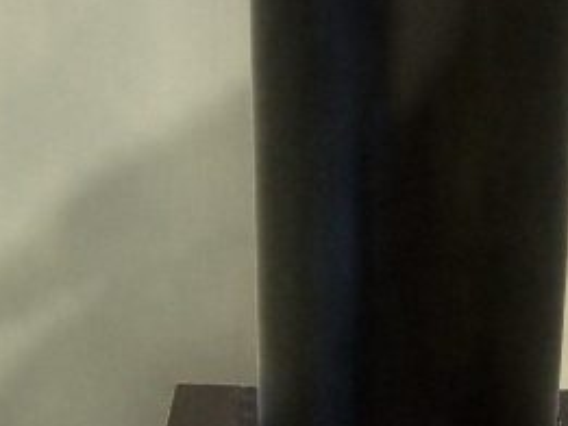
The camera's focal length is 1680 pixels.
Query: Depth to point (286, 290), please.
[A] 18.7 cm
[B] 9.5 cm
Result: B
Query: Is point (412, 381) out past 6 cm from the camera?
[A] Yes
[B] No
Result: A
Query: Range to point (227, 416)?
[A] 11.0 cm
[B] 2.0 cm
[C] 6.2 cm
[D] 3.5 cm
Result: A
